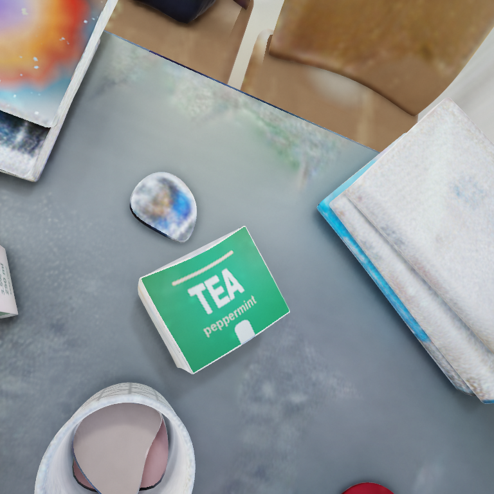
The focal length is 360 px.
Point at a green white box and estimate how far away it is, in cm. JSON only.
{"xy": [193, 324], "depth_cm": 23.6}
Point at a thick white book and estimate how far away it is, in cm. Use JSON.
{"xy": [476, 366], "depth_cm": 32.4}
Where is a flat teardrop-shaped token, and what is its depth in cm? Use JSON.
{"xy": [155, 196], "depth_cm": 32.8}
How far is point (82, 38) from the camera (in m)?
0.30
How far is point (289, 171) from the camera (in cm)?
37.9
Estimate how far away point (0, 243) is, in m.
0.28
